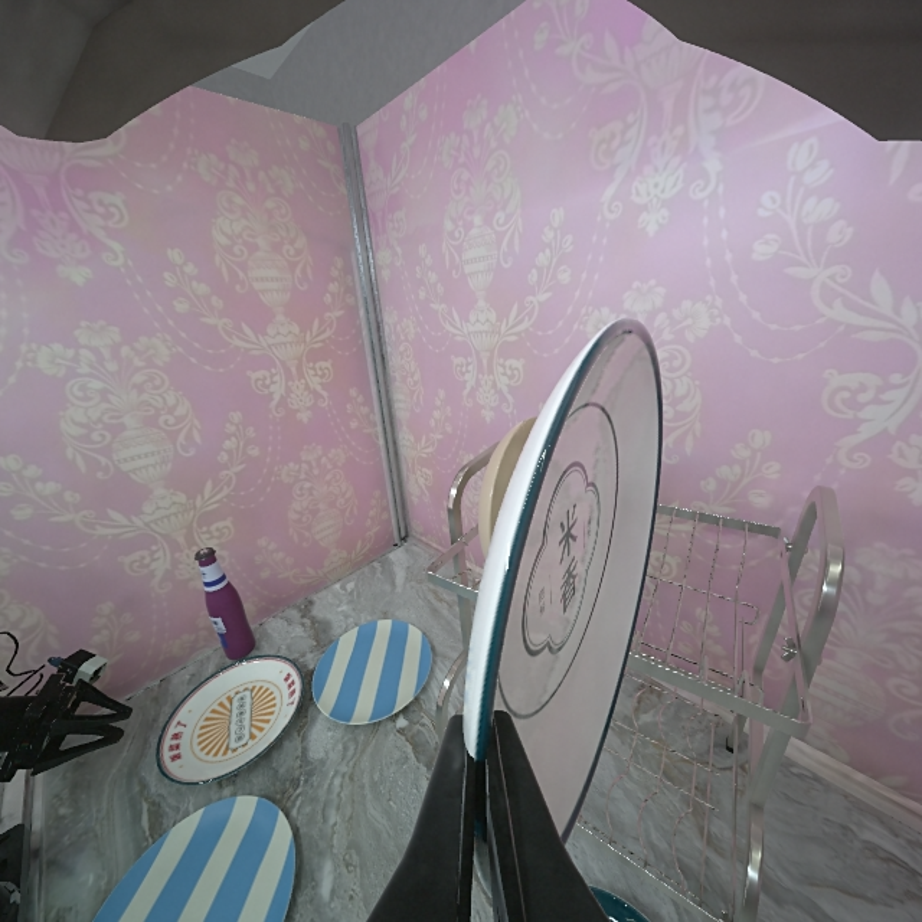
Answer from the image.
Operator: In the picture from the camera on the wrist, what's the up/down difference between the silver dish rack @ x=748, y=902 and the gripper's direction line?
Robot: Down: 32.9 centimeters.
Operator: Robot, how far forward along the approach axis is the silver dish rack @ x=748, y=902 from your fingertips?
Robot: 12.5 centimeters.
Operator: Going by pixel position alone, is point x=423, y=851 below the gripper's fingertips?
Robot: Yes.
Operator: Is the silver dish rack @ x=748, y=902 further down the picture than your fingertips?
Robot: Yes.
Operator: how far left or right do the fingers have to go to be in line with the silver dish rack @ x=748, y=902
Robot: Right: 21.9 centimeters.
